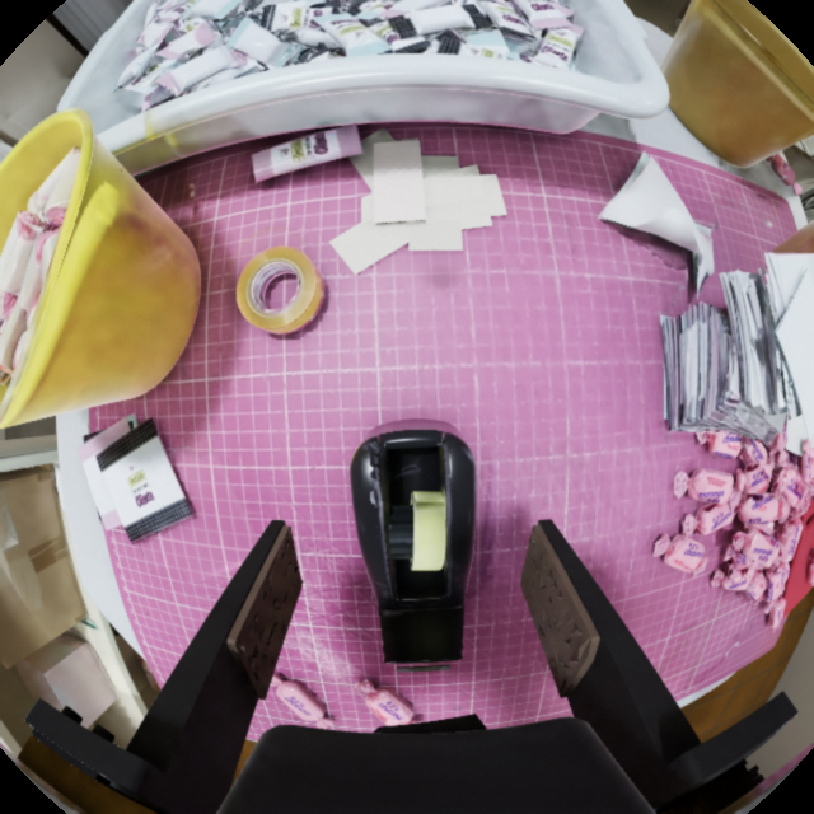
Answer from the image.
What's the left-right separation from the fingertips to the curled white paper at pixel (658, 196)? 15.4 cm right
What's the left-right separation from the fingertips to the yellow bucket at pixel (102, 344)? 12.8 cm left
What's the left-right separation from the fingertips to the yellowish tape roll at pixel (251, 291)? 8.2 cm left
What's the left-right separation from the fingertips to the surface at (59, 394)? 14.7 cm left
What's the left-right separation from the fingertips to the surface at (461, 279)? 2.7 cm right
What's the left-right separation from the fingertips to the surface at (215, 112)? 9.3 cm left
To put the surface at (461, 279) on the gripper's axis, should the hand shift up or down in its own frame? up
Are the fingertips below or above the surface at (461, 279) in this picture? below
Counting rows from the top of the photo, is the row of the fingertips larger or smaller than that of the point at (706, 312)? larger
